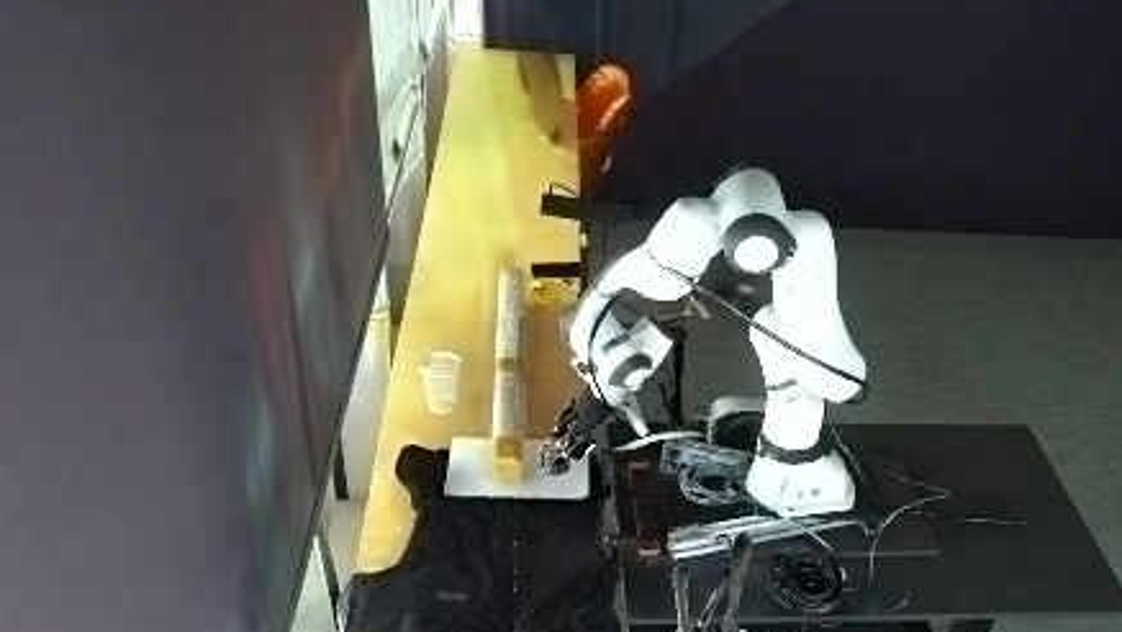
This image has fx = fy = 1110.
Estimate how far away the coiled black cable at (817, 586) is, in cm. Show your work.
Physical size ≈ 14.8 cm
Edges: (778, 565), (847, 602)
Size in pixels = √((847 - 778)² + (602 - 565)²) = 78 px
Distance = focal length · physical size / size in pixels = 1110 · 14.8 / 78 = 210.6 cm
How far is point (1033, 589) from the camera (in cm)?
218.7
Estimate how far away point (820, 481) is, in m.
2.197
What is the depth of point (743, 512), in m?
2.276
